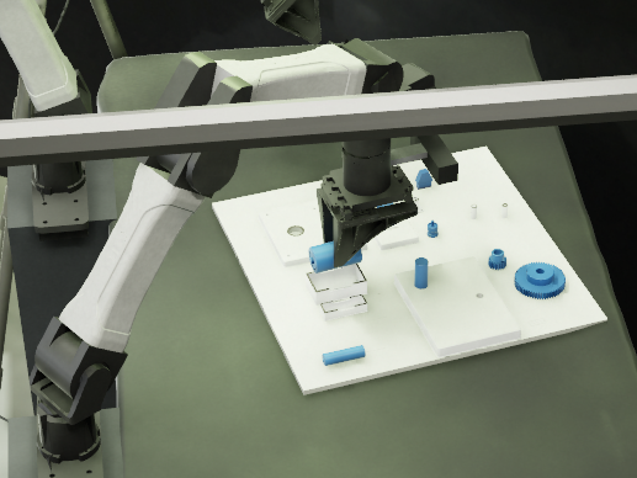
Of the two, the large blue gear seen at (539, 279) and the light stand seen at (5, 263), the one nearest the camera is the large blue gear.
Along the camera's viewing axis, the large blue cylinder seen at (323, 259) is 2.34m out.
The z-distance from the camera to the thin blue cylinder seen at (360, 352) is 2.28m.
